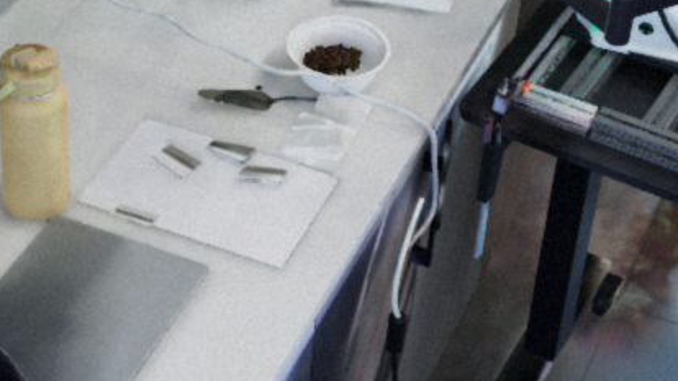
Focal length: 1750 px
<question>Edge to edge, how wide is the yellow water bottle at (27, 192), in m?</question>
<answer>0.09m</answer>
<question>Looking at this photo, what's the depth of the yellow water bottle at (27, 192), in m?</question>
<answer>2.30m</answer>
